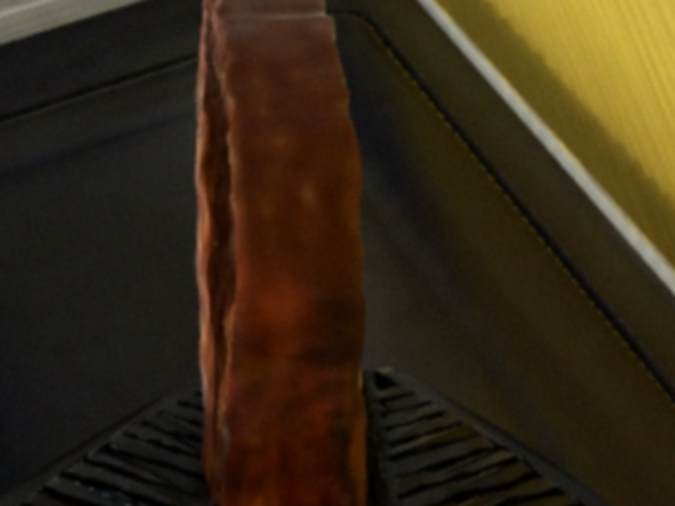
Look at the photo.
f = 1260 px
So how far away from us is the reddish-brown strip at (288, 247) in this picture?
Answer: Roughly 0.128m
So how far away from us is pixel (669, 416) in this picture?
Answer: Roughly 0.321m
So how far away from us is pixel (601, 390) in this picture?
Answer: Roughly 0.327m
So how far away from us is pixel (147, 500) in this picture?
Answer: Roughly 0.128m
